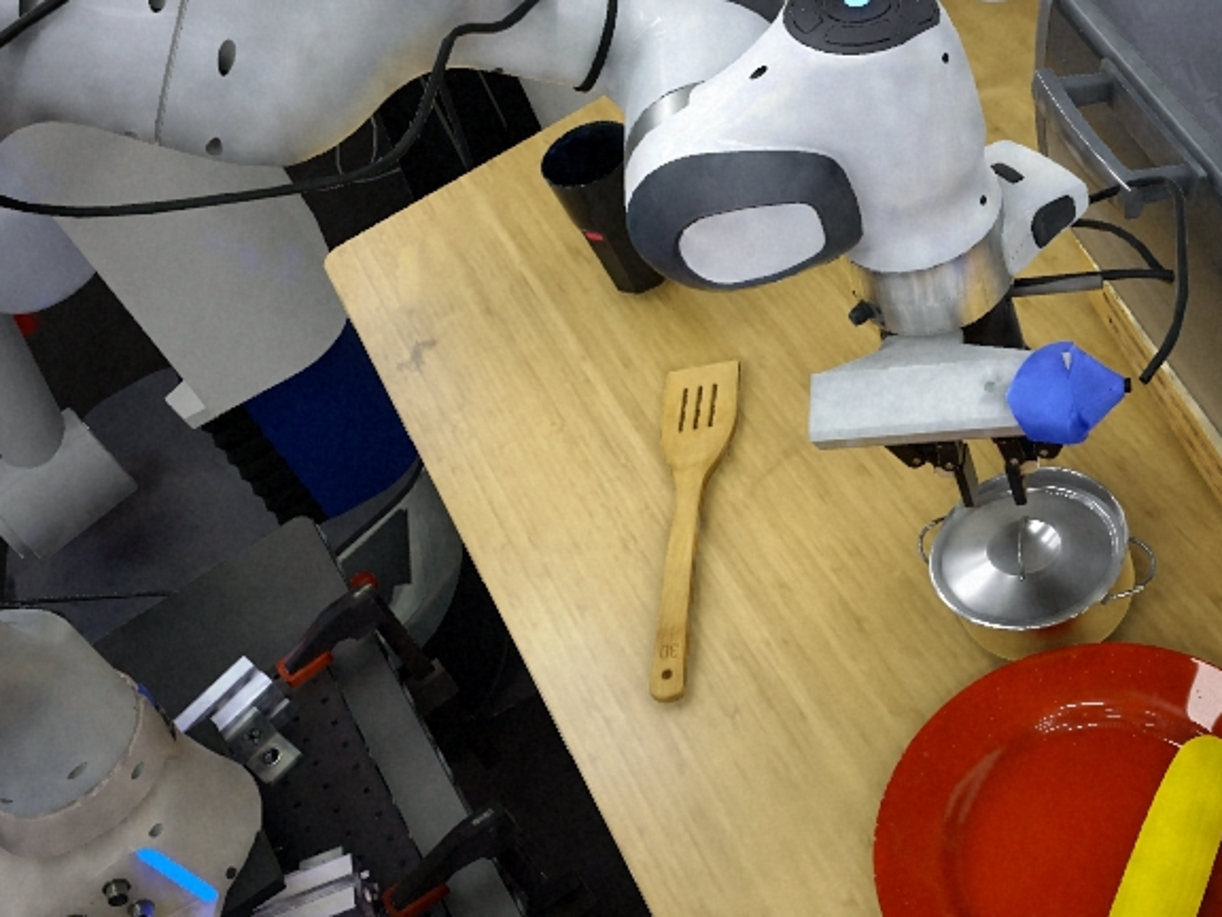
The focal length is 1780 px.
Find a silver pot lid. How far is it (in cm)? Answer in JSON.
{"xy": [1083, 538], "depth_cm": 109.6}
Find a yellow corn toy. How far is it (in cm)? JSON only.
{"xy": [1203, 797], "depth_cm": 97.9}
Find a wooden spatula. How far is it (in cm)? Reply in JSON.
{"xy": [703, 434], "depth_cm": 132.0}
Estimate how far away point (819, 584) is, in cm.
120.7
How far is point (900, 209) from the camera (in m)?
0.85
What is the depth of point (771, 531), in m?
1.25
